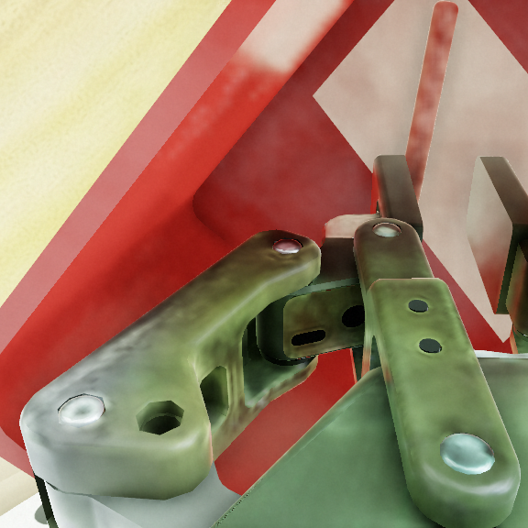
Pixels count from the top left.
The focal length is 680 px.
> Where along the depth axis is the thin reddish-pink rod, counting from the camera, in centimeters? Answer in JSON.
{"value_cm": 16.8}
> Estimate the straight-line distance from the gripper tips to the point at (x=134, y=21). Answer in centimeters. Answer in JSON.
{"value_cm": 8.8}
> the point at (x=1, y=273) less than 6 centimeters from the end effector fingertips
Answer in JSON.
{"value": false}
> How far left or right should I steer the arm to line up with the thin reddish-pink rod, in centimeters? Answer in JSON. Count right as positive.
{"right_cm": -0.4}
